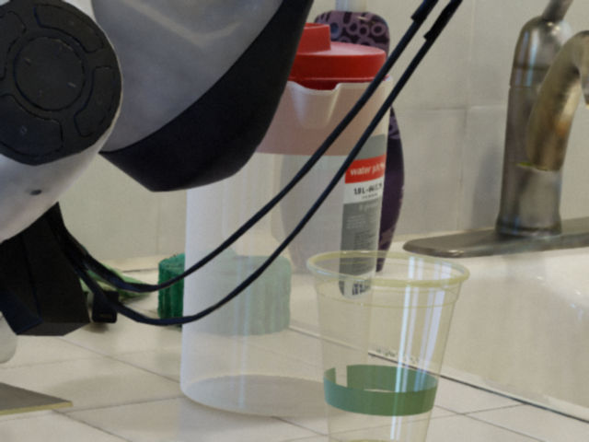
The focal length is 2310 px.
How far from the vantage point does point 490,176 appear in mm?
2091

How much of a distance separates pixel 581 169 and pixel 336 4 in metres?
0.419

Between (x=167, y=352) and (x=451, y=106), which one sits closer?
(x=167, y=352)

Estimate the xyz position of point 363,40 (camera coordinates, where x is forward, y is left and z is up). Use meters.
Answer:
(1.830, -0.055, 0.143)

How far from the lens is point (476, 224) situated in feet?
6.852

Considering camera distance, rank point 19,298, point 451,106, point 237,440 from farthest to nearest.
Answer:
point 451,106, point 237,440, point 19,298

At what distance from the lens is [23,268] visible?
3.663 feet

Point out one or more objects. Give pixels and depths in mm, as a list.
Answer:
- clear plastic cup (374, 376): 1284 mm

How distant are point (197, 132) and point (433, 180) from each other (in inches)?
39.90

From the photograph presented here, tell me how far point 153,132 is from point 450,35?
1.010 metres

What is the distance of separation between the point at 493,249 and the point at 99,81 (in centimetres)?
105.8

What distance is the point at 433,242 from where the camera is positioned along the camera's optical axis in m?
1.994

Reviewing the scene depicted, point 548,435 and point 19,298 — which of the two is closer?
point 19,298

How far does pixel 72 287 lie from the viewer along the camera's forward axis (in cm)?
113.7

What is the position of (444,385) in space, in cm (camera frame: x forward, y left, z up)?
(150.9, -9.8, -10.7)

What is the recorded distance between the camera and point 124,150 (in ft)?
3.474

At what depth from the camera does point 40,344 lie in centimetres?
155.7

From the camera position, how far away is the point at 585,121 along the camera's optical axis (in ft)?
7.081
